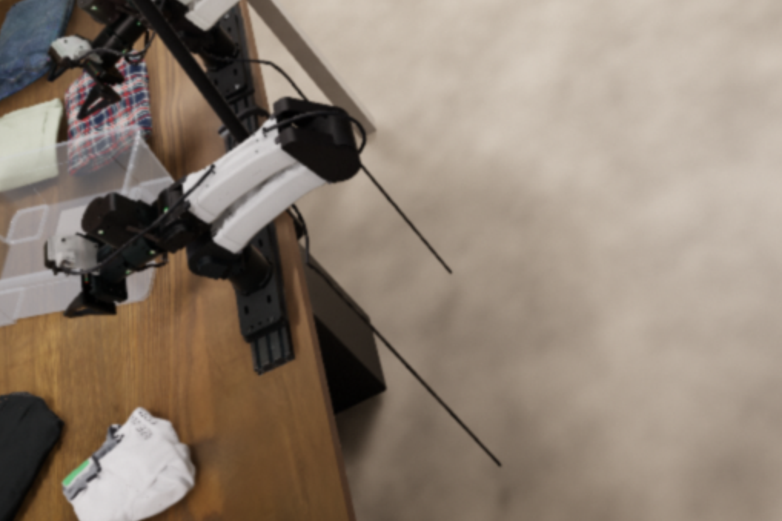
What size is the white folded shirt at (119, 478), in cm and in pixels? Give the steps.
Physical span ≈ 18.2 cm
Opposite edges: (73, 509), (179, 440)
Apparent span = √((179 − 73)² + (509 − 440)²) = 126 px
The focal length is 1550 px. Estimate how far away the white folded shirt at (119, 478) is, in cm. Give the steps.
Depth = focal length × physical span / apparent span = 1550 × 18.2 / 126 = 223.9 cm
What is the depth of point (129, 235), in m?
2.225
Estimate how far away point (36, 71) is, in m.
3.019
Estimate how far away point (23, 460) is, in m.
2.365
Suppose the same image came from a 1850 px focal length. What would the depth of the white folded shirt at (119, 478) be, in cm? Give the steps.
Depth = focal length × physical span / apparent span = 1850 × 18.2 / 126 = 267.2 cm
